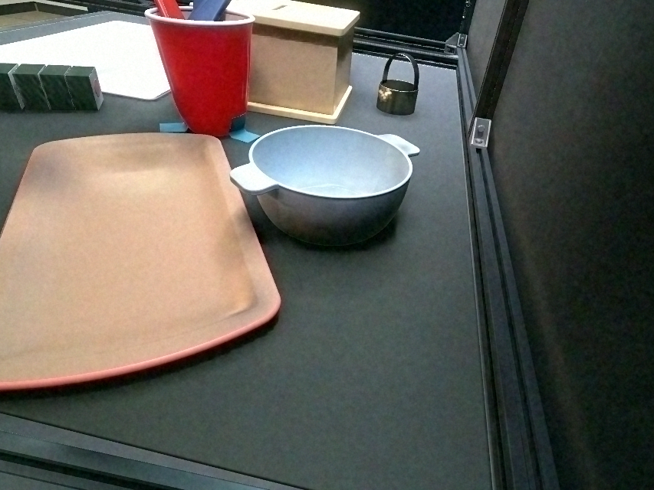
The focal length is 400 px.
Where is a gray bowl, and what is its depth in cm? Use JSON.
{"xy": [323, 172], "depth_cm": 36.9}
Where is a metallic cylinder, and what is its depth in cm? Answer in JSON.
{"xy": [391, 98], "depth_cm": 54.1}
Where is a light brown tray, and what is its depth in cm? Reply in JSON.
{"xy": [69, 308], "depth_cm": 22.1}
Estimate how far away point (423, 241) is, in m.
0.322
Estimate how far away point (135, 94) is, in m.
0.481
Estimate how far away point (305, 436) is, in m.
0.186
